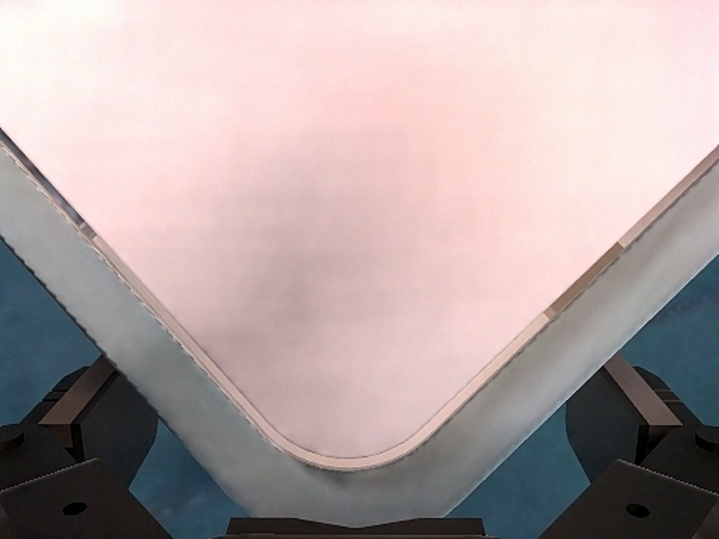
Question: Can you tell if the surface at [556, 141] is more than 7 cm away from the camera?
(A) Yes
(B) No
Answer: A

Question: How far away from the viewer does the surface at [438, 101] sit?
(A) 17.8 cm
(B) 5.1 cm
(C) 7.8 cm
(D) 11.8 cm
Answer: D

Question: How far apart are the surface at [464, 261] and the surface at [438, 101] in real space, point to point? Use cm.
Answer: 2.7 cm

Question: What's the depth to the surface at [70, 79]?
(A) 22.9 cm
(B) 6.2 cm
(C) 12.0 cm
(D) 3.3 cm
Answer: C

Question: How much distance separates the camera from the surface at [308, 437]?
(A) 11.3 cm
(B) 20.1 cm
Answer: A

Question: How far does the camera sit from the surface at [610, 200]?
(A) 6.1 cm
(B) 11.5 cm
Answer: B

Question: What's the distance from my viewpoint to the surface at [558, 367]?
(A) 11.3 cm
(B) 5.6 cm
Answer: A

